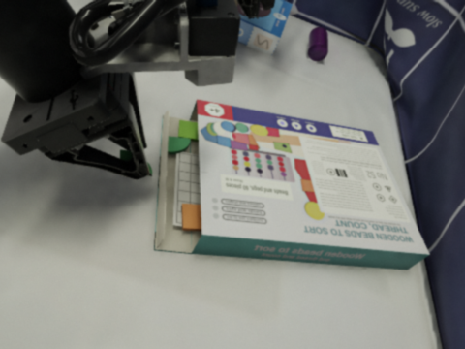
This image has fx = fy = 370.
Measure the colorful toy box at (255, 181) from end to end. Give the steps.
Physical size: about 25.3 cm
Edges: (158, 174), (400, 192)
Size in pixels = sqrt((400 - 158)^2 + (192 - 174)^2) = 243 px
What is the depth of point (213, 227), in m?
0.294
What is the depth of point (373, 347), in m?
0.304
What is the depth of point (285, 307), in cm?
30.4
